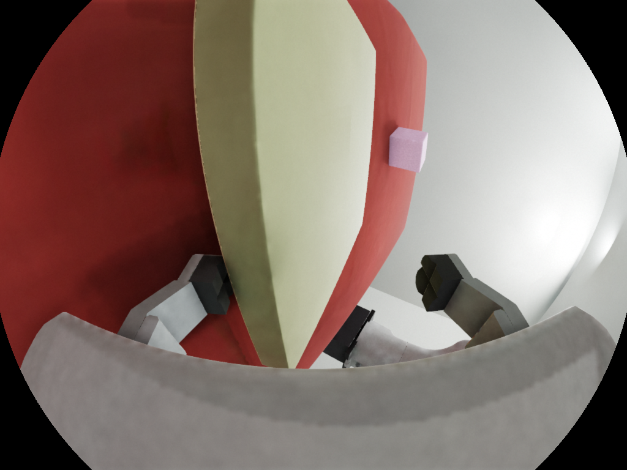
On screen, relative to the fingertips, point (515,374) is lower.
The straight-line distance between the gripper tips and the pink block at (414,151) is 32.1 cm.
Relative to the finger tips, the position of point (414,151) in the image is higher.
